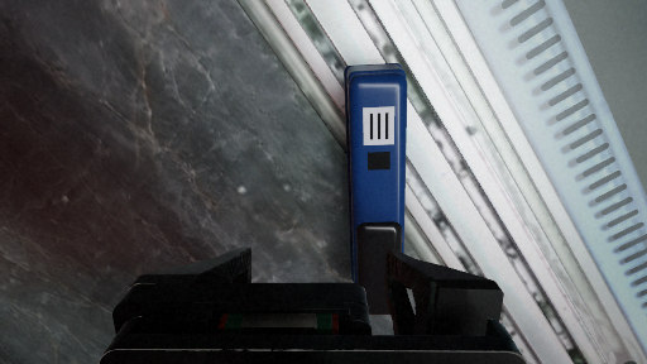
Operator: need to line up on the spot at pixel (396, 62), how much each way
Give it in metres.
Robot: right: 0.046m, up: 0.091m
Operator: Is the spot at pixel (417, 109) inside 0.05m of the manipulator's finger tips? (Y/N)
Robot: N
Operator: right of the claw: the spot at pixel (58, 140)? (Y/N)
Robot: N
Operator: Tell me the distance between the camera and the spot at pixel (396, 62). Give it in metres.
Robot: 0.249m
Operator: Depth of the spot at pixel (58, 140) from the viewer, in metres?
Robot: 0.272m
